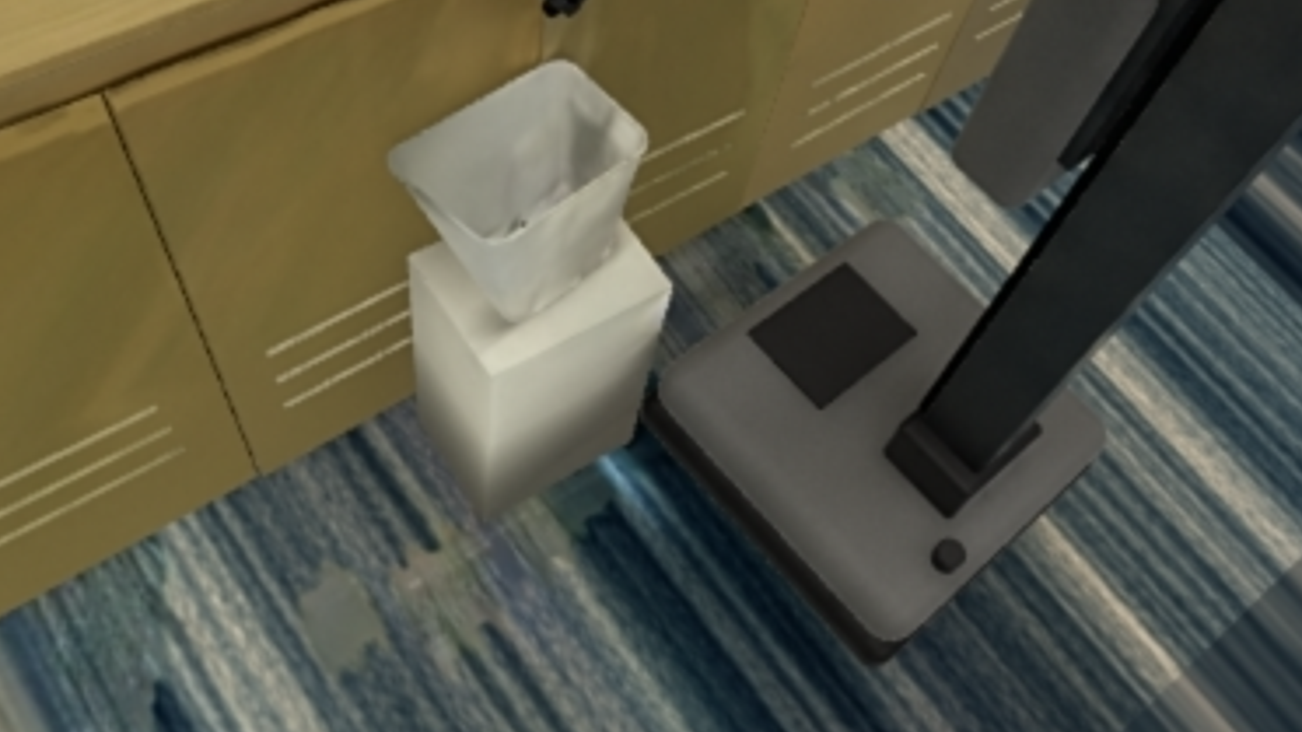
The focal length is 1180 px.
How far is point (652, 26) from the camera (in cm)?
135.0
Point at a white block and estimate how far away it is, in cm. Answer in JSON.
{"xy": [498, 443], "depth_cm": 144.3}
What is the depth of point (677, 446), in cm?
162.8
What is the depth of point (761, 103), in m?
1.68
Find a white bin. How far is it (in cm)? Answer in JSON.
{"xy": [509, 145], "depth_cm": 129.5}
